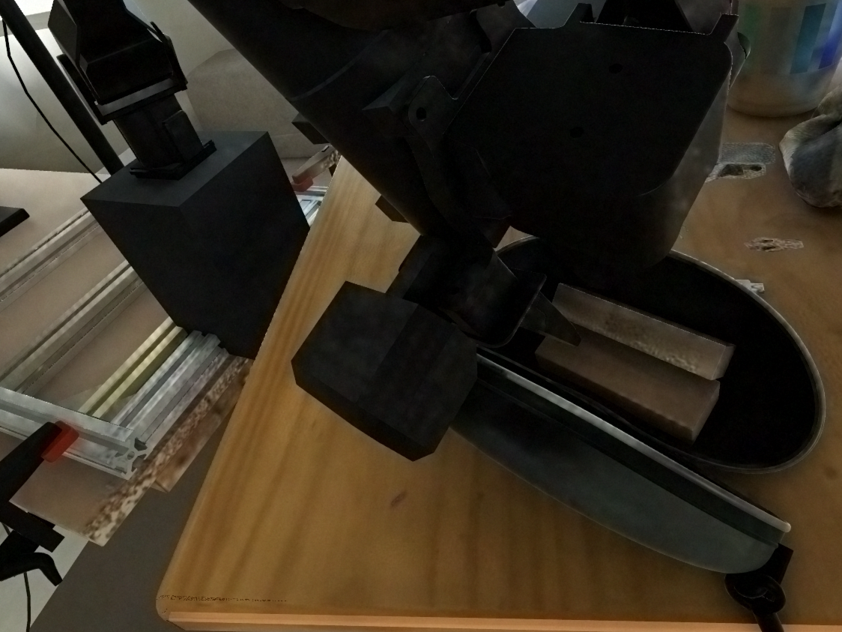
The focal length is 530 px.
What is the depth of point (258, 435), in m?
0.272
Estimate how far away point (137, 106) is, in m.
0.488
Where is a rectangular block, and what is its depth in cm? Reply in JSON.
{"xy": [652, 327], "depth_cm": 22.1}
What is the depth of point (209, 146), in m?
0.547
